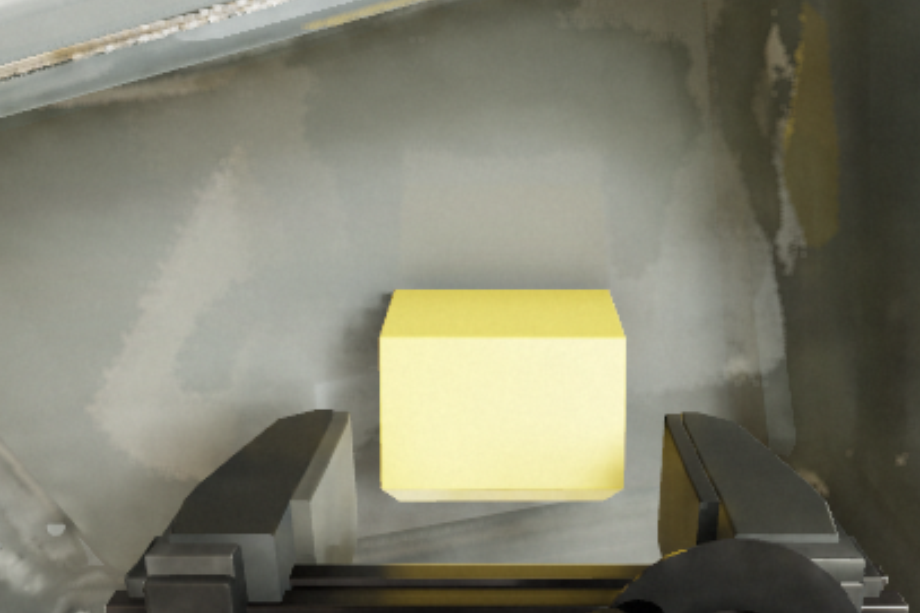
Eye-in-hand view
More than 6 centimetres wide: is that true of the yellow block at pixel <502, 374>?
A: Yes
B: No
Answer: B
distance camera the yellow block at pixel <502, 374>
A: 14.9 centimetres
B: 7.8 centimetres
Answer: A
